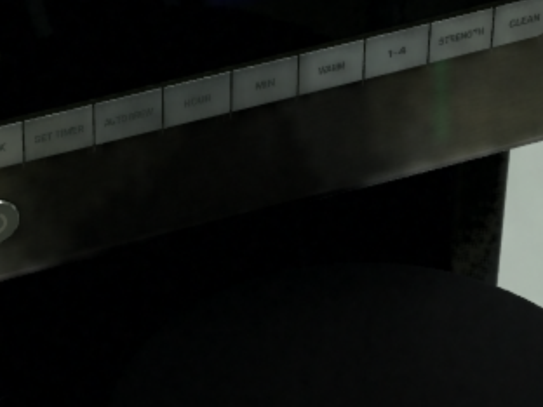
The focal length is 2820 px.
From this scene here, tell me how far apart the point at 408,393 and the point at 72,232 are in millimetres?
85

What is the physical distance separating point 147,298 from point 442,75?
0.245 meters

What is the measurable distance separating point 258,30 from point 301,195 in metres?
0.052

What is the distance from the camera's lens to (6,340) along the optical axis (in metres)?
0.871

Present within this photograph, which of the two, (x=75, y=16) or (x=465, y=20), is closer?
(x=75, y=16)

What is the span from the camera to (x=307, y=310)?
0.663m

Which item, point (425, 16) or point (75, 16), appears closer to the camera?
point (75, 16)

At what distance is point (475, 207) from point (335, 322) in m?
0.123

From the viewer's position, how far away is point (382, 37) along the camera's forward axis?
638mm

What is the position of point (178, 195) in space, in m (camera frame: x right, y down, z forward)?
(-0.021, -0.002, 0.644)

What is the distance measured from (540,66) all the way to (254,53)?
0.254 ft

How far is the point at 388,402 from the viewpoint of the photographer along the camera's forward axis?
0.638 m

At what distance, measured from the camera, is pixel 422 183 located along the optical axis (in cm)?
78.9

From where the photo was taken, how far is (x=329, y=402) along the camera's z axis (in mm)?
638

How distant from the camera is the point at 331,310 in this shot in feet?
2.176

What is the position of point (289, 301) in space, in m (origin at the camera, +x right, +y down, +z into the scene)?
(0.004, 0.023, 0.666)

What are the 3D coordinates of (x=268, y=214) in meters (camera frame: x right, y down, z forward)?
(-0.001, 0.003, 0.849)

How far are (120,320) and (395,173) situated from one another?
0.234m

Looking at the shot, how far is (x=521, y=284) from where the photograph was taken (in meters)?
0.989

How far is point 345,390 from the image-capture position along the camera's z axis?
64.1 cm
